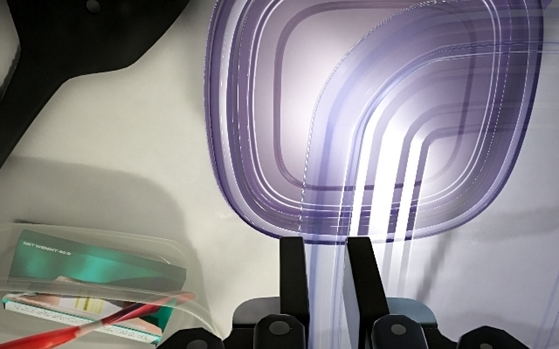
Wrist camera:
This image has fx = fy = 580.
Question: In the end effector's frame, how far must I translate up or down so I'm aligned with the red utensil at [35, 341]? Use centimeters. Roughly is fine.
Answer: 10 centimeters down

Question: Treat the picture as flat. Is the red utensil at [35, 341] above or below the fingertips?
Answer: below

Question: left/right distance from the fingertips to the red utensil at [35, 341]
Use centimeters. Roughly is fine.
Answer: 13 centimeters to the left

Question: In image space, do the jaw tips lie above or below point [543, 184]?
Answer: below

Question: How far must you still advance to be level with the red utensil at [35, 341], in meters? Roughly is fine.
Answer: 0.07 meters

